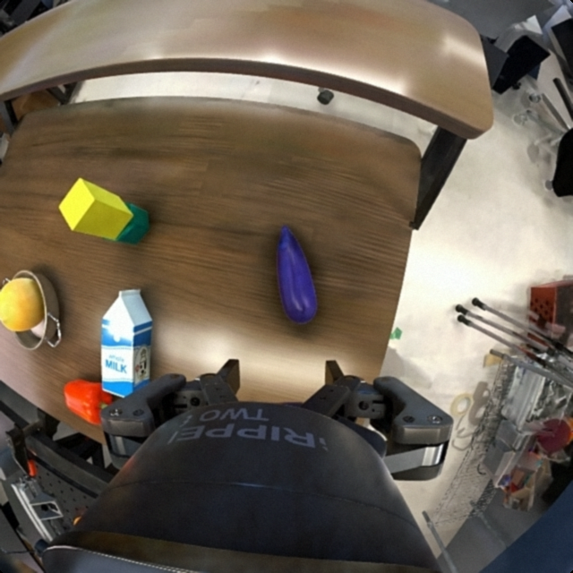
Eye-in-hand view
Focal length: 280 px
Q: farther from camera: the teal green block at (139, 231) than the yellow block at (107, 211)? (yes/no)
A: Yes.
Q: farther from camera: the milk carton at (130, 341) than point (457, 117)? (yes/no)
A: Yes.
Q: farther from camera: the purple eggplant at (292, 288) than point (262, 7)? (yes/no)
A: Yes.
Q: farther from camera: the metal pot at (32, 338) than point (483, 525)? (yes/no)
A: No.
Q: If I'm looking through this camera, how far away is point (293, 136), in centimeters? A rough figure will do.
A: I'd estimate 26 cm.
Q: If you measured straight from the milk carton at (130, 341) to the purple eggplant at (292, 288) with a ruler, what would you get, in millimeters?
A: Around 158 mm, point to point.
